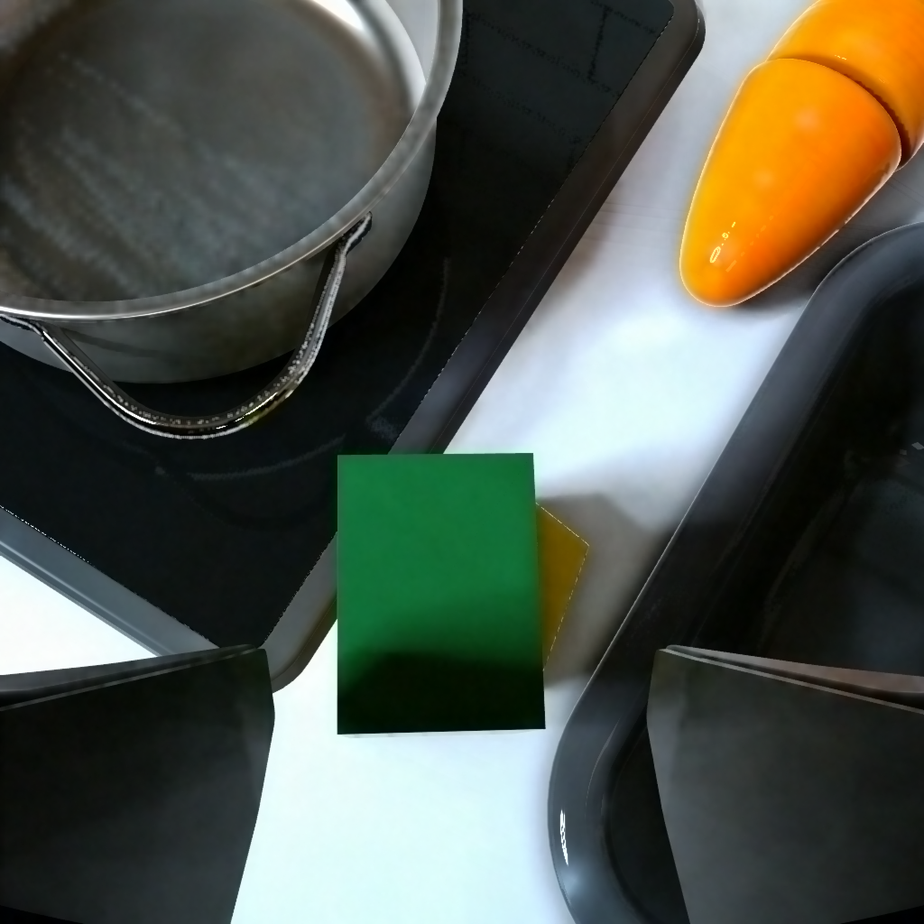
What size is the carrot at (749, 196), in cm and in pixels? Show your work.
Physical size ≈ 4.8 cm
Endpoints: (680, 270), (858, 84)
Apparent size = sqrt((858 - 680)^2 + (270 - 84)^2) = 257 px
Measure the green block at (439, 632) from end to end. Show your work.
Physical size ≈ 3.6 cm
Endpoints: (437, 454), (441, 735)
Apparent size = sqrt((441 - 437)^2 + (735 - 454)^2) = 281 px
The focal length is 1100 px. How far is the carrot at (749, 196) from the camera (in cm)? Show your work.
Depth = focal length * physical size / apparent size = 1100 * 4.8 / 257 = 20.5 cm
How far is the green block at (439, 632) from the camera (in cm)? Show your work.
Depth = focal length * physical size / apparent size = 1100 * 3.6 / 281 = 14.1 cm
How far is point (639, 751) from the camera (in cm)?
22.8
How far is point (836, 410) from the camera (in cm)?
27.0
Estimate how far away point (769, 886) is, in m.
0.083
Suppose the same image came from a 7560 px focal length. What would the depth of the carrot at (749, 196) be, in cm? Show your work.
Depth = focal length * physical size / apparent size = 7560 * 4.8 / 257 = 141.2 cm
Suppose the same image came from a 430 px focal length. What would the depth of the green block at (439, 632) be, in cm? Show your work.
Depth = focal length * physical size / apparent size = 430 * 3.6 / 281 = 5.5 cm
